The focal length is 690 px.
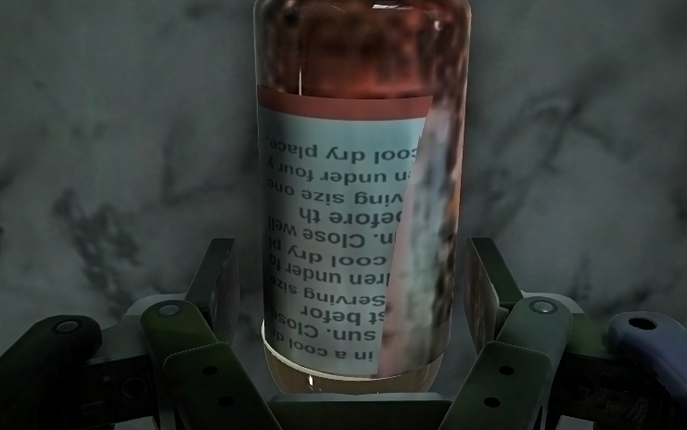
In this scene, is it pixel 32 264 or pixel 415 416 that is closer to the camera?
pixel 415 416

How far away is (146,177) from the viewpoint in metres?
0.198

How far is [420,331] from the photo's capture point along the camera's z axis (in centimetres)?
16.4

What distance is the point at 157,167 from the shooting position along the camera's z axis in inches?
7.74

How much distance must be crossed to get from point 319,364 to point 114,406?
4.8 centimetres

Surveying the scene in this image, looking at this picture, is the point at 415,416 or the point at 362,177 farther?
the point at 362,177

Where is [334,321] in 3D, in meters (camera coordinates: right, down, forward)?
(-0.002, 0.024, 0.159)

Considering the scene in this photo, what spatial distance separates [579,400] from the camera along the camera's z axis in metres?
0.138

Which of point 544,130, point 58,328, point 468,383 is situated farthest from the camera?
point 544,130

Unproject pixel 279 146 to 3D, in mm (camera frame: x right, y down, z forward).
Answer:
(-14, -15, 151)

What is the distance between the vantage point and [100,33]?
18.3cm

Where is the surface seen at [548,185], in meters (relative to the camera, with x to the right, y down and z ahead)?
(0.059, -0.009, 0.199)

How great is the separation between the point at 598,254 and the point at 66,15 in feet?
0.539

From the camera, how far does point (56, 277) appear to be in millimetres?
209

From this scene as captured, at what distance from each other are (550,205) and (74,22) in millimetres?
141

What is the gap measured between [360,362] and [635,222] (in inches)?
3.83

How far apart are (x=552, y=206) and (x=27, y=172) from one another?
15.1cm

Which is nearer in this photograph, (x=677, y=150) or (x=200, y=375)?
(x=200, y=375)

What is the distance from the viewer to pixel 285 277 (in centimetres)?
16.1

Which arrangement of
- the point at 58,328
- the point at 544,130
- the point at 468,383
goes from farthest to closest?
the point at 544,130
the point at 58,328
the point at 468,383

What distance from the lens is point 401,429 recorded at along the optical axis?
10.9cm

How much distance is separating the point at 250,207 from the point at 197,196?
1.5 cm

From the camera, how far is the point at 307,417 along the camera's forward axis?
112 millimetres
